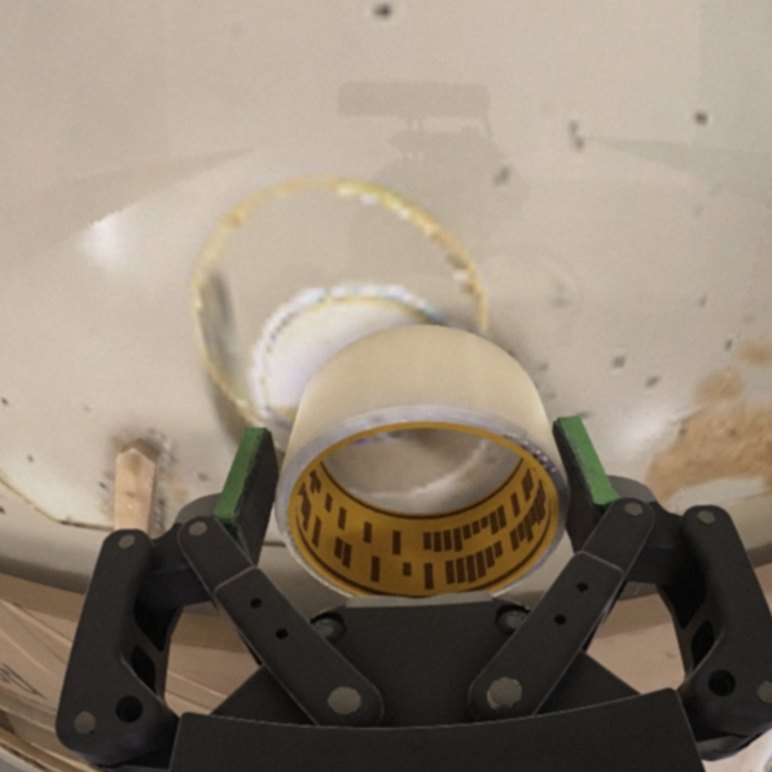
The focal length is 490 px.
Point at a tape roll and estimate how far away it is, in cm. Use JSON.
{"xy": [452, 391], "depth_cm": 11.8}
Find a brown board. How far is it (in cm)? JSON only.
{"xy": [17, 709], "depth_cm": 26.8}
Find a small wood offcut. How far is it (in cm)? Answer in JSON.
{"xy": [137, 491], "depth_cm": 17.2}
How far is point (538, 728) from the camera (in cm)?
3.5
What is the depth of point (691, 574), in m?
0.10
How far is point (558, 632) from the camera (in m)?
0.08
